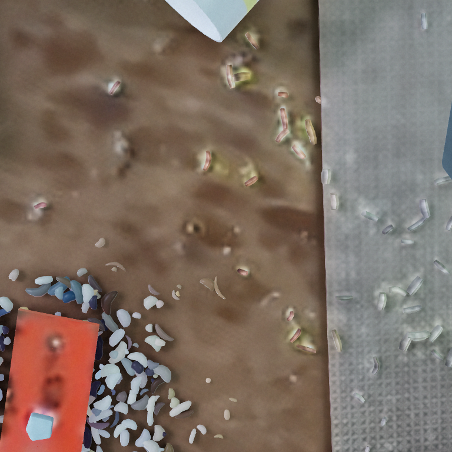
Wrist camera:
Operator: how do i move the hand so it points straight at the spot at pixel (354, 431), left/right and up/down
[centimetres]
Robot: The move is 7 cm right and 19 cm down.
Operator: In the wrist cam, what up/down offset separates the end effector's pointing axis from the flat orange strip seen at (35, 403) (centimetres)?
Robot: Shift 17 cm down to line up.
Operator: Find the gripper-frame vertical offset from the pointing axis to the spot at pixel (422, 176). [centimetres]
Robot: Offset is 9 cm down.
